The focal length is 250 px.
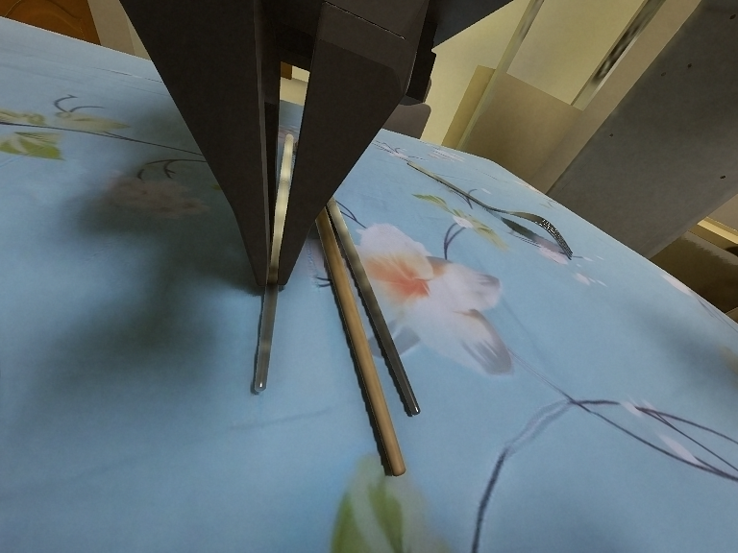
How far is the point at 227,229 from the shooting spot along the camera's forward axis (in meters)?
0.119

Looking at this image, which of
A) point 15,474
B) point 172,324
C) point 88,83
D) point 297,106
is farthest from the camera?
point 297,106

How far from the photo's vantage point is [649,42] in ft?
3.699

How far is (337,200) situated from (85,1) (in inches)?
45.34

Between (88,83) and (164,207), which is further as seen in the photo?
(88,83)

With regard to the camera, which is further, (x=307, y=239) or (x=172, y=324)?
(x=307, y=239)

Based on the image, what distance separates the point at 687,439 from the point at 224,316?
194 mm

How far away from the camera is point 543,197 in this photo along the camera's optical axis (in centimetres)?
37.4

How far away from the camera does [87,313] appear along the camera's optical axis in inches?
2.90

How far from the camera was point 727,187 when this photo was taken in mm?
313

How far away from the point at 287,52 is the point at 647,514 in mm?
185

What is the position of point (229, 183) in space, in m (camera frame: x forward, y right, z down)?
(0.059, -0.033, -0.022)

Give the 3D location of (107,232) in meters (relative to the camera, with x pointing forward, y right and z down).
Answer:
(0.097, -0.102, -0.017)

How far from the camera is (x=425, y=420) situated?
0.080 m

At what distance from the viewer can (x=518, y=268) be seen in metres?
0.178

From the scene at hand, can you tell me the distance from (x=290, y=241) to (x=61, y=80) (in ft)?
0.831

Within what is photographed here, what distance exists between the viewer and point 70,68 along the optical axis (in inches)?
7.73
